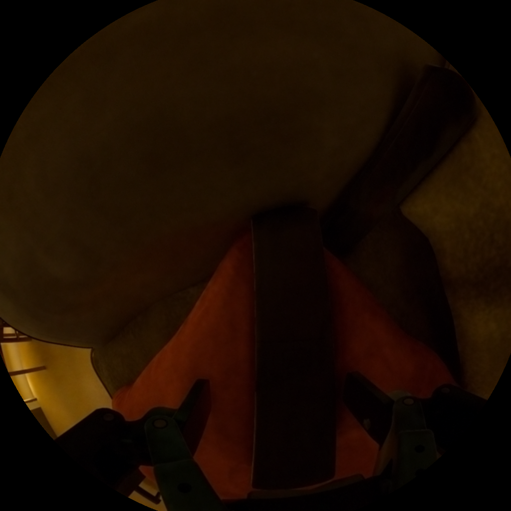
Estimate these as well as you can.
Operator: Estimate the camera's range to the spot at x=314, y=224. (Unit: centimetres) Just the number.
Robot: 13.4
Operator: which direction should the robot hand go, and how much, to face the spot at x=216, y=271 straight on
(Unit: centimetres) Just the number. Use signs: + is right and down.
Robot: [-4.5, -7.1]
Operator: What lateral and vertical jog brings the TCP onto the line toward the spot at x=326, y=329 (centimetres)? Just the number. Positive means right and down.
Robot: [2.9, -3.4]
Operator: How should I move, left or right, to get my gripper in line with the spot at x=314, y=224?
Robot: right
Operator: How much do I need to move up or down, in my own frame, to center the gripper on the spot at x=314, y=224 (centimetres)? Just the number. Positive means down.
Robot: -10.4
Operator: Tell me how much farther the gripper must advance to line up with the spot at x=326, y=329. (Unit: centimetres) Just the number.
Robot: 0.6
